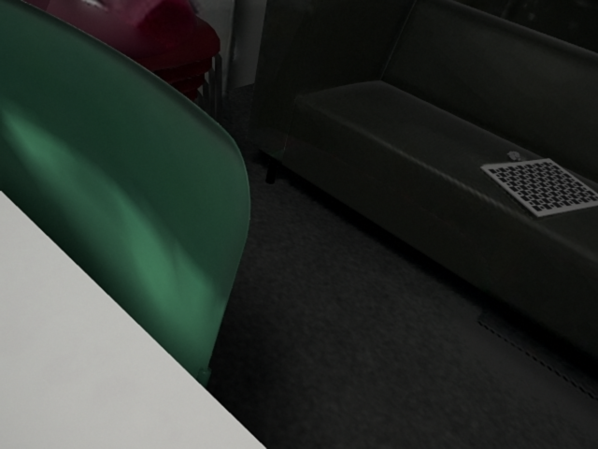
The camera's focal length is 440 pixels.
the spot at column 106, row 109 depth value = 40 centimeters
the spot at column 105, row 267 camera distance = 45 centimeters
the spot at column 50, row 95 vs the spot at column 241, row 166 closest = The spot at column 241, row 166
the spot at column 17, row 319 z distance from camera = 20 centimeters
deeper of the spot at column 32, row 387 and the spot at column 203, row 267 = The spot at column 203, row 267
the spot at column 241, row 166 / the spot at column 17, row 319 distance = 15 centimeters
